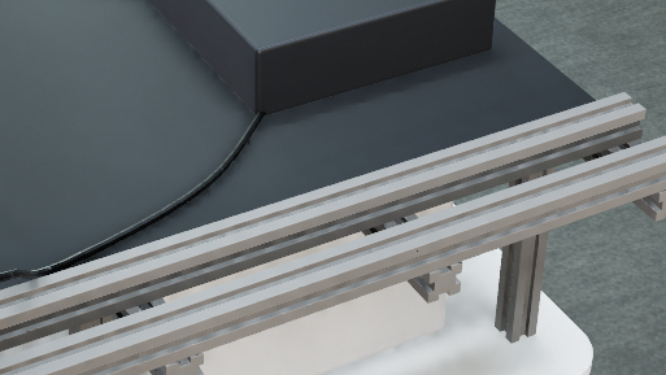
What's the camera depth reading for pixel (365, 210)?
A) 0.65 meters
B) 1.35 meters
B
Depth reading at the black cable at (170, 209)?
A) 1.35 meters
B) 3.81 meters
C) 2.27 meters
A
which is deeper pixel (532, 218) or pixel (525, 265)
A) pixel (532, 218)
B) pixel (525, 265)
B
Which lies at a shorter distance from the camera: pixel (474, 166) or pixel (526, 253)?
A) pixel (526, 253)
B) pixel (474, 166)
B
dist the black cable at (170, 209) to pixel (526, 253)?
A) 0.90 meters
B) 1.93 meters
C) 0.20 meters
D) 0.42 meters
D
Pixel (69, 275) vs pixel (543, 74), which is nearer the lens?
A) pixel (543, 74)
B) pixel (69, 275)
B
